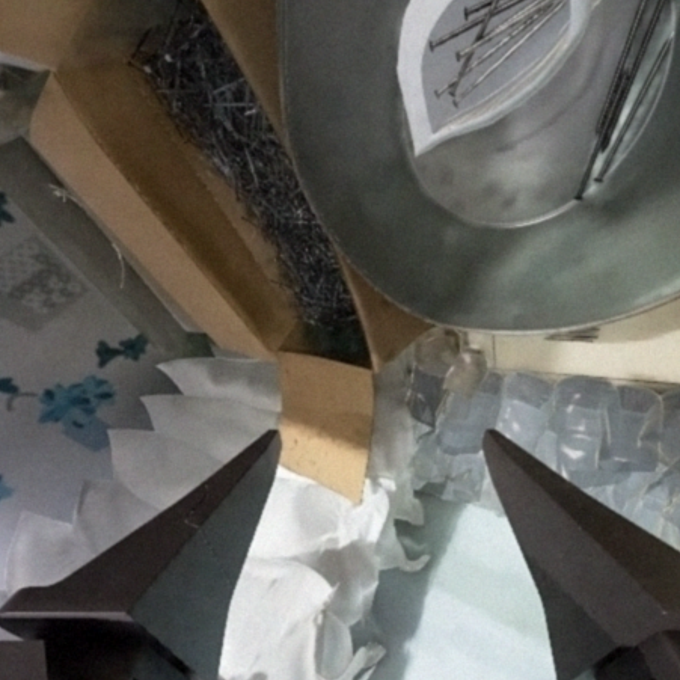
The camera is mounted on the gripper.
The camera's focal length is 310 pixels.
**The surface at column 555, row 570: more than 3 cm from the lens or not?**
yep

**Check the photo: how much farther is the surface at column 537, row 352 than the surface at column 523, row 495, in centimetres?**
The surface at column 537, row 352 is 46.7 cm farther back.

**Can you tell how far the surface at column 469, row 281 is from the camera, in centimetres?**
I'd estimate 25.1 cm.

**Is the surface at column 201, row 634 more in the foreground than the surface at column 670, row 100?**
yep

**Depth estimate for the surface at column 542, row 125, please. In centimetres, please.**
20.8 cm.

